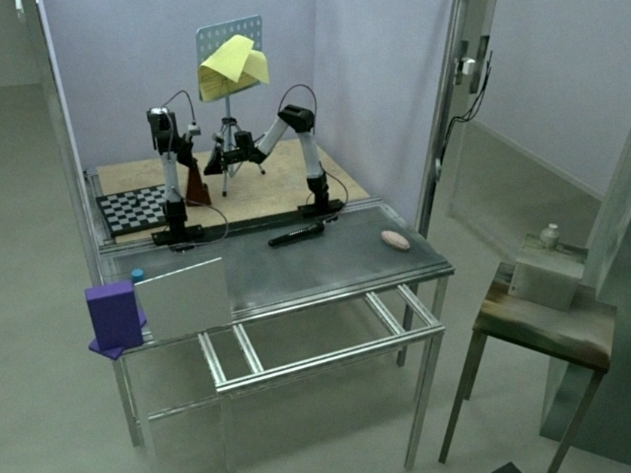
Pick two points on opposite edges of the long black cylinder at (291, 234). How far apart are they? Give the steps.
True size ≈ 23.8 cm
Edges: (268, 241), (324, 226)
Size in pixels = √((324 - 268)² + (241 - 226)²) = 58 px
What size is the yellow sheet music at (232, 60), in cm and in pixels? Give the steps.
True size ≈ 28.7 cm
Edges: (200, 91), (253, 42)
Size in pixels = √((253 - 200)² + (91 - 42)²) = 72 px
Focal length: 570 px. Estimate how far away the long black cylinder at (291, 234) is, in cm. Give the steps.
Distance from the camera = focal length × true size / size in pixels = 570 × 23.8 / 58 = 233.9 cm
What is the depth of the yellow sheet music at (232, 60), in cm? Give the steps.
Distance from the camera = focal length × true size / size in pixels = 570 × 28.7 / 72 = 227.2 cm
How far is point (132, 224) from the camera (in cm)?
226.9
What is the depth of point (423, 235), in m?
2.31
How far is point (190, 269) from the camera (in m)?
1.66
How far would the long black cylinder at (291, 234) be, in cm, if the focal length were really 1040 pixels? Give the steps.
Distance from the camera = focal length × true size / size in pixels = 1040 × 23.8 / 58 = 426.8 cm
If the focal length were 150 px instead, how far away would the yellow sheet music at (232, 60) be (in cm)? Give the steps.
Distance from the camera = focal length × true size / size in pixels = 150 × 28.7 / 72 = 59.8 cm
